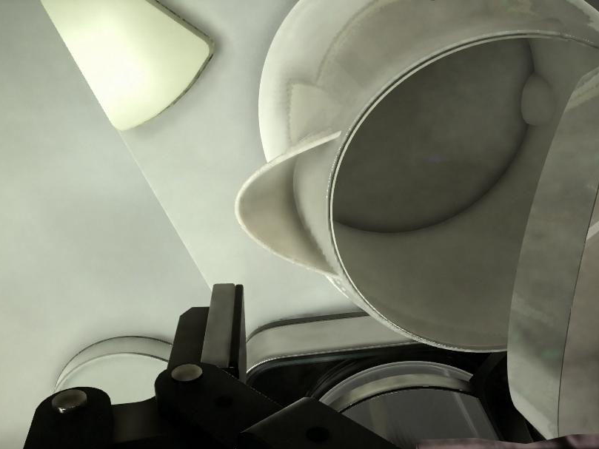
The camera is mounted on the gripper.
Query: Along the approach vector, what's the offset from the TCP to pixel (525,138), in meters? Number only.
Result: 0.235
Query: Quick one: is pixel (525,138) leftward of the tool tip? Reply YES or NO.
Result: NO
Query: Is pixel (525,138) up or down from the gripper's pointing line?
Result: down
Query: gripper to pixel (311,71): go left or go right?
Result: left
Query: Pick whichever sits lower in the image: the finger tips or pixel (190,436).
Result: pixel (190,436)
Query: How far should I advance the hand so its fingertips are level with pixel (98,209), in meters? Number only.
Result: 0.383
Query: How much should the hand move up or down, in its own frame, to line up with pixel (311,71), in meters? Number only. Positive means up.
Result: 0.040
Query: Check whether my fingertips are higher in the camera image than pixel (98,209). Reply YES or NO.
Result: NO
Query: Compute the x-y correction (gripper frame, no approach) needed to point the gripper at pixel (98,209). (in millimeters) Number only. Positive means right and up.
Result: -176, -107
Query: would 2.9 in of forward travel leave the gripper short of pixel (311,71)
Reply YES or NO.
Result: YES
